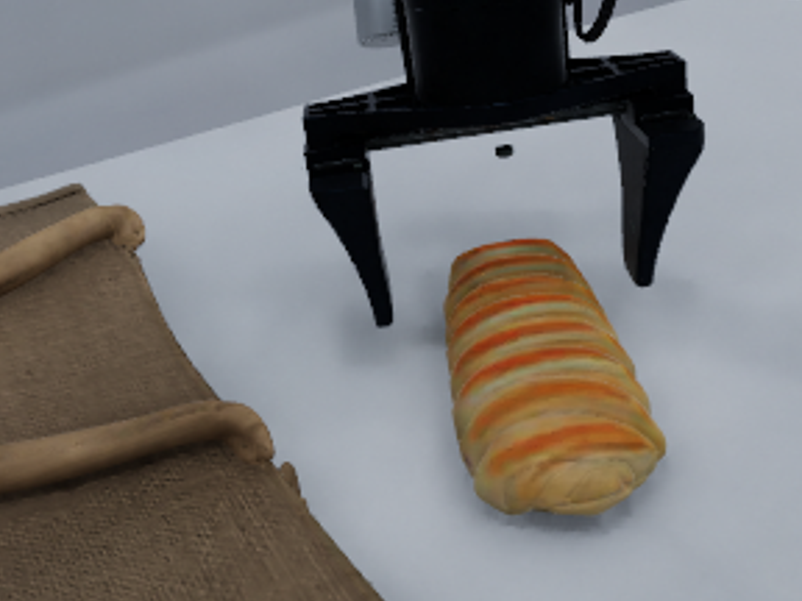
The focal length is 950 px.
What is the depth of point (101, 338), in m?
0.375
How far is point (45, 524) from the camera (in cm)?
29.2
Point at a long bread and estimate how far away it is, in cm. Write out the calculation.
Location: (510, 315)
Edges: (452, 417), (620, 345)
Size in the image = √((620 − 452)² + (417 − 345)²) = 183 px
True size ≈ 6.7 cm
Distance = focal length × true size ÷ size in the image = 950 × 6.7 ÷ 183 = 34.8 cm
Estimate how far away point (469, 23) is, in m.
0.326
